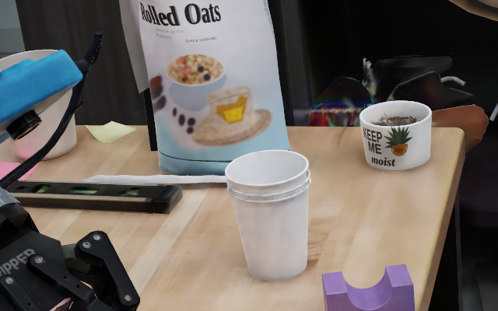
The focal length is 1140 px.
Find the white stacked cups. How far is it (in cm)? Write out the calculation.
Location: (270, 248)
Edge pixels: (240, 235), (307, 227)
Size in the image = sqrt((307 - 240)**2 + (235 - 227)**2) = 67 px
Real size ~ 6.4 cm
Depth = focal length * real size / size in the image = 1140 * 6.4 / 67 = 108.9 cm
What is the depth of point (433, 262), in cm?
110.1
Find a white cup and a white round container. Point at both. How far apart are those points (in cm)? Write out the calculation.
White cup: at (275, 163), depth ~ 110.1 cm
White round container: at (397, 145), depth ~ 126.0 cm
Gap across the image ~ 13.9 cm
Depth gap = 126.0 - 110.1 = 15.9 cm
Straight-line distance = sqrt(gap across the image**2 + depth gap**2) = sqrt(13.9**2 + 15.9**2) = 21.1 cm
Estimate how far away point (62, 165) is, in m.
1.397
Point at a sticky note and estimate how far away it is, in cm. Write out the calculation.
Location: (109, 129)
Edge pixels: (92, 135), (135, 128)
Size in the image = sqrt((135 - 92)**2 + (135 - 128)**2) = 44 px
Real size ~ 5.7 cm
Depth = focal length * real size / size in the image = 1140 * 5.7 / 44 = 147.7 cm
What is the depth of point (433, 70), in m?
1.815
